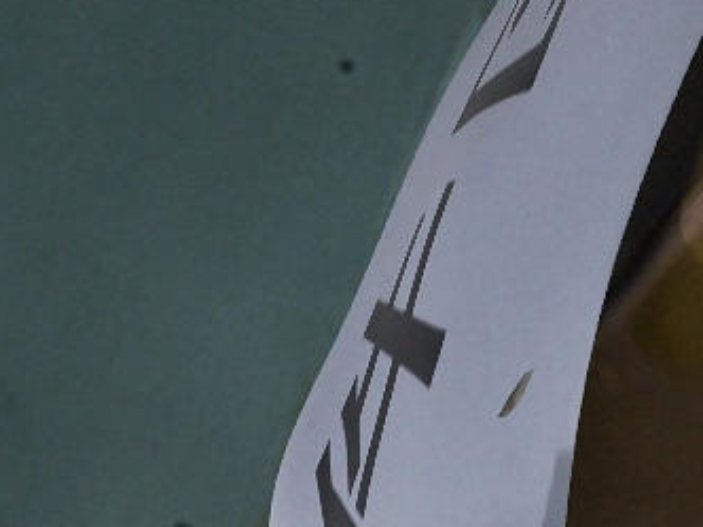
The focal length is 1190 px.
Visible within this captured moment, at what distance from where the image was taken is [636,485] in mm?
144

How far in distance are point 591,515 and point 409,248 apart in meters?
0.093

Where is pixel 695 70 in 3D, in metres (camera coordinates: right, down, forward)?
(0.036, -0.020, 0.125)

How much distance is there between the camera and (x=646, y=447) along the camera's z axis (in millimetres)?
138

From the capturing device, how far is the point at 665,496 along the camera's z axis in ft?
0.472

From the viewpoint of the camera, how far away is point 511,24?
23.9 cm

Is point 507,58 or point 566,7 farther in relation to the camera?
point 507,58

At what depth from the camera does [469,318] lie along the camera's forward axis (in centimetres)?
16.6

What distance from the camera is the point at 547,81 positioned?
16.9cm

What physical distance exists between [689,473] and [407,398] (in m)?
0.060

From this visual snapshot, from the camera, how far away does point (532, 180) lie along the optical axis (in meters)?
0.160

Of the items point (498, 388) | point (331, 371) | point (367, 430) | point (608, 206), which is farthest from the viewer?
point (331, 371)

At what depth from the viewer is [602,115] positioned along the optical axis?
14.2 cm

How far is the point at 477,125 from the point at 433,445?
0.066 m

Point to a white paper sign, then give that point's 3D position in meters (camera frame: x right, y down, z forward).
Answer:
(524, 248), at (0.022, -0.002, 0.154)

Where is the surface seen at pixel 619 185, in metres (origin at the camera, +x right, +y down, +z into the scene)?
(0.027, -0.008, 0.121)

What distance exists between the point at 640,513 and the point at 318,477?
114 millimetres
